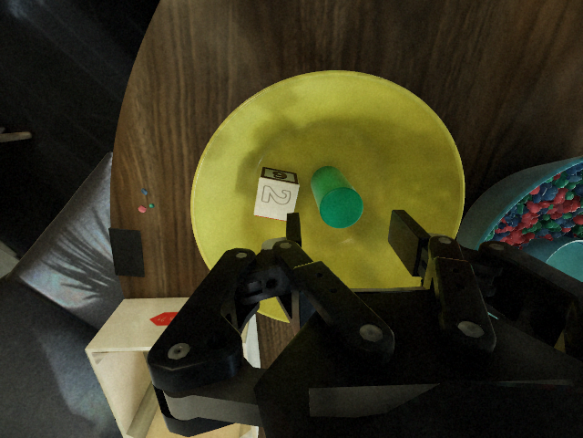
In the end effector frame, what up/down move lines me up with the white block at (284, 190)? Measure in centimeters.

up 0.8 centimetres

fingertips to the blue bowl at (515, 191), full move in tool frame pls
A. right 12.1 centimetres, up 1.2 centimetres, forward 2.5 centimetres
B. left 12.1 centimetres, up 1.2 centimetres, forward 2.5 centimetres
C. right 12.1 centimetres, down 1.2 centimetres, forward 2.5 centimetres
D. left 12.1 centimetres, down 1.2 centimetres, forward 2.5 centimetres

A

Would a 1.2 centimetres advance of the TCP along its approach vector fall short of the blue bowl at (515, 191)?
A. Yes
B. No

A

